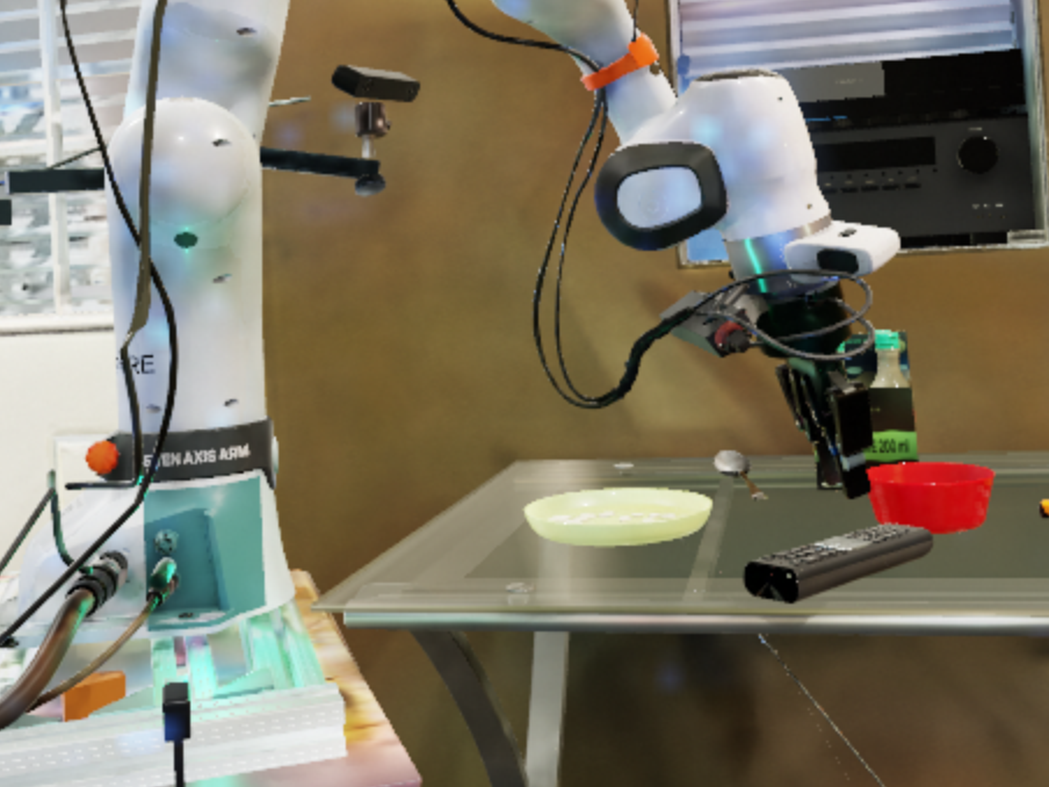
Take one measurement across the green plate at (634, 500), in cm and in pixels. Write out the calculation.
Actual size ≈ 17.1 cm
Opposite edges: (526, 516), (707, 516)
Apparent size = 707 − 526 = 181 px
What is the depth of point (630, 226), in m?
1.004
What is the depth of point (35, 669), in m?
0.769
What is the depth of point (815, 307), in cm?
99.0
